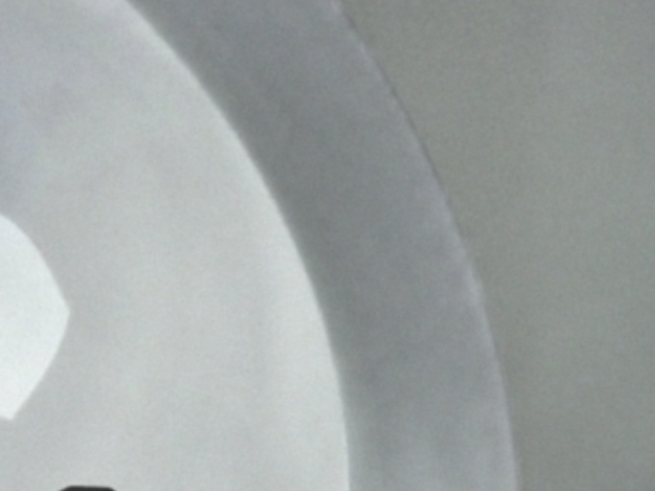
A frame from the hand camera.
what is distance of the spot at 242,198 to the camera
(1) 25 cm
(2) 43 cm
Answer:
1
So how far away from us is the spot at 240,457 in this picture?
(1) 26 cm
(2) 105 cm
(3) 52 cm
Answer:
1
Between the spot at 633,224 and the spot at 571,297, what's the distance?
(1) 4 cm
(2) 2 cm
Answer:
2
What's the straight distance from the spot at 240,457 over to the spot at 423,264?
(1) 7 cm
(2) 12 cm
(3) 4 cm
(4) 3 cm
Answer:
2
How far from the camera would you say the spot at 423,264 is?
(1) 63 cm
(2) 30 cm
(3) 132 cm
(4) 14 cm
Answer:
4
